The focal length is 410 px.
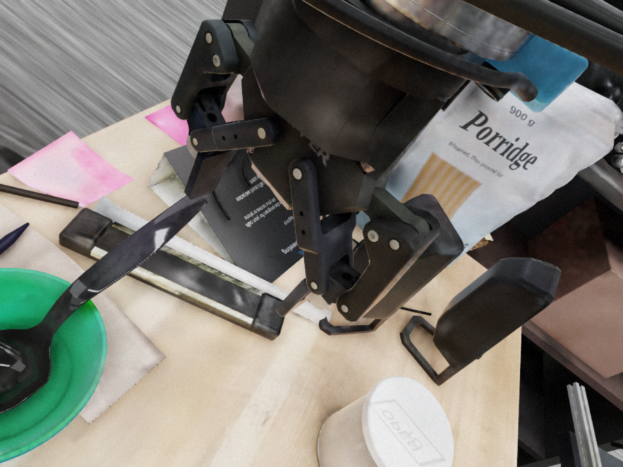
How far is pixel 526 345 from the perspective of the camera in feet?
4.932

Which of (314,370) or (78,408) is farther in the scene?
(314,370)

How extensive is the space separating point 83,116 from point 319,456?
6.292 ft

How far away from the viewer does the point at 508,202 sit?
0.472 m

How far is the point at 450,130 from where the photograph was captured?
0.436 m

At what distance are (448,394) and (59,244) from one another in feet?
1.396

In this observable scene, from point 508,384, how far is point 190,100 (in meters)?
0.508

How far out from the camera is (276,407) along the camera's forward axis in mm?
359

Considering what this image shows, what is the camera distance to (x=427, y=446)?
0.302 m

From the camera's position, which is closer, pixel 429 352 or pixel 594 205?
pixel 429 352

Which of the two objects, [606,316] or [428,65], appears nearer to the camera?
[428,65]

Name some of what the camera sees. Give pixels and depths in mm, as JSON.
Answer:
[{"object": "long black bar", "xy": [222, 301], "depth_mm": 381}, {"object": "black utensil", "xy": [27, 350], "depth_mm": 283}, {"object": "pink sticky note", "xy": [72, 163], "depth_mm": 407}, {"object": "dark pencil", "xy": [11, 190], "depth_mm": 358}]

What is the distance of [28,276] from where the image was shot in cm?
27.6

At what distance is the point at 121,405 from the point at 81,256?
13.6cm

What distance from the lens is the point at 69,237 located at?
0.347 meters

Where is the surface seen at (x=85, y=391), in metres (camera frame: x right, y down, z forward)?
(-0.141, 0.099, 0.252)

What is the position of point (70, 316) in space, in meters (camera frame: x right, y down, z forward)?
(-0.172, 0.059, 0.290)

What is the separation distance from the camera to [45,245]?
34.6cm
